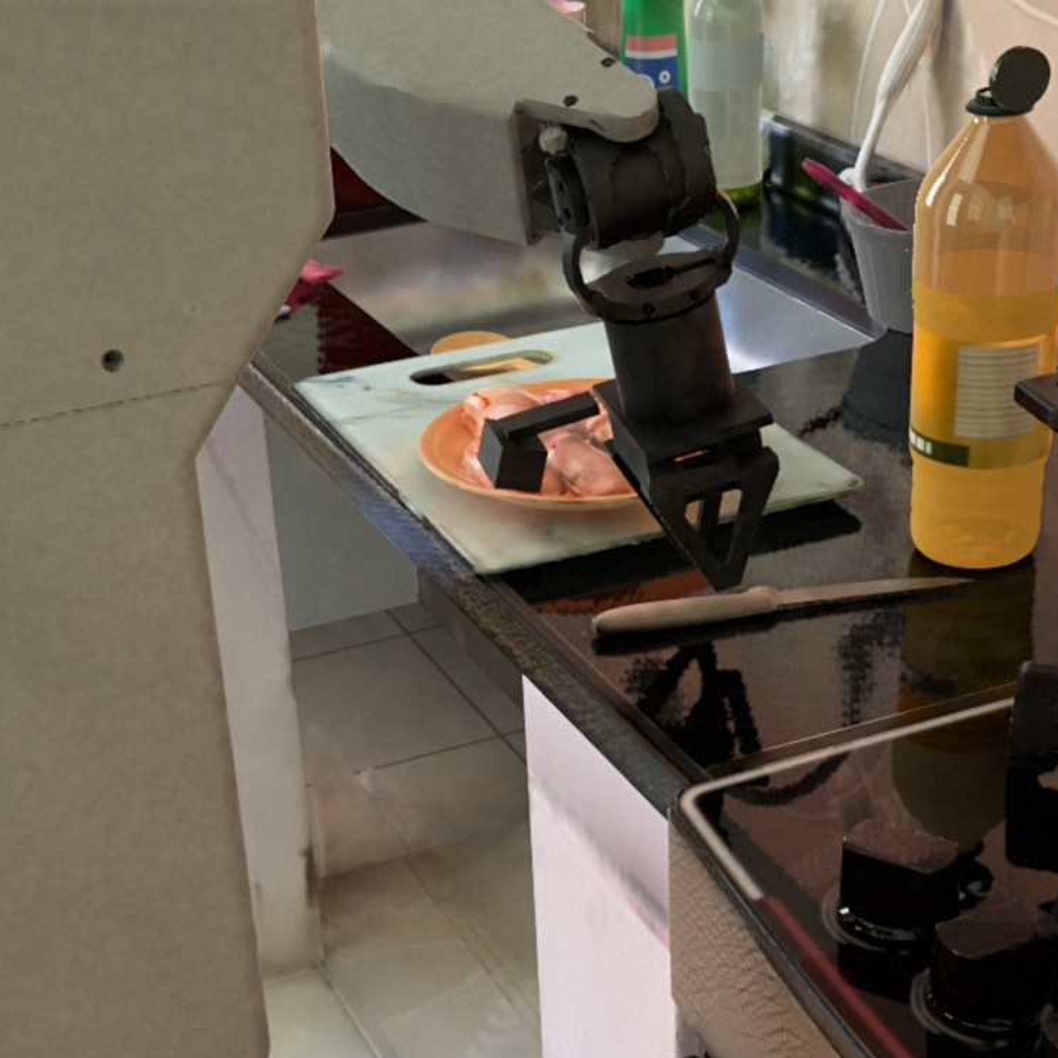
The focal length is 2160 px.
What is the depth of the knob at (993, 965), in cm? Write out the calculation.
Real span ≈ 4.9 cm
Edge pixels: (991, 1037), (995, 906)
Span in the image = √((995 − 991)² + (1037 − 906)²) = 131 px
Depth = focal length × real span ÷ span in the image = 2160 × 4.9 ÷ 131 = 80.8 cm
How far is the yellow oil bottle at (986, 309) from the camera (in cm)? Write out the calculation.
Real span ≈ 26.9 cm
Edge pixels: (968, 568), (1005, 51)
Span in the image = √((1005 − 968)² + (568 − 51)²) = 518 px
Depth = focal length × real span ÷ span in the image = 2160 × 26.9 ÷ 518 = 112.2 cm
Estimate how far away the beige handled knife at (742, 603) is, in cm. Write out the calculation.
Real span ≈ 18.4 cm
Edge pixels: (591, 625), (920, 578)
Span in the image = √((920 − 591)² + (625 − 578)²) = 332 px
Depth = focal length × real span ÷ span in the image = 2160 × 18.4 ÷ 332 = 119.7 cm
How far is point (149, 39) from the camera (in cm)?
68.4
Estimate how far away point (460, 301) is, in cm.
194.2
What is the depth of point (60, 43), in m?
0.674
